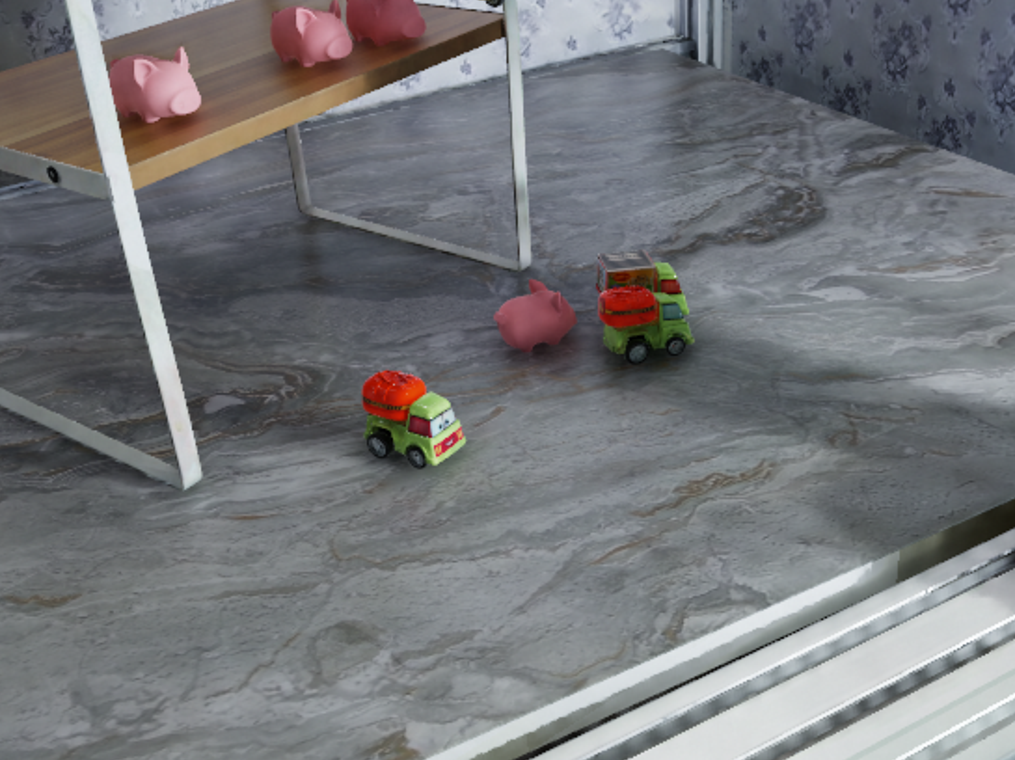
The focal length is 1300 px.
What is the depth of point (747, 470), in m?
0.610
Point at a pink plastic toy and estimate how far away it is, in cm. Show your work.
Location: (310, 38)
Endpoints: (272, 44), (344, 24)
Size in the image = √((344 − 272)² + (44 − 24)²) = 75 px
Real size ≈ 4.2 cm
Depth = focal length × real size ÷ size in the image = 1300 × 4.2 ÷ 75 = 72.8 cm
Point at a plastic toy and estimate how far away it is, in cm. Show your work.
Location: (416, 434)
Endpoints: (411, 374), (415, 467)
Size in the image = √((415 − 411)² + (467 − 374)²) = 93 px
Real size ≈ 4.5 cm
Depth = focal length × real size ÷ size in the image = 1300 × 4.5 ÷ 93 = 62.9 cm
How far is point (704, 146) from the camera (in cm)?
100.4
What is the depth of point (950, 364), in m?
0.685
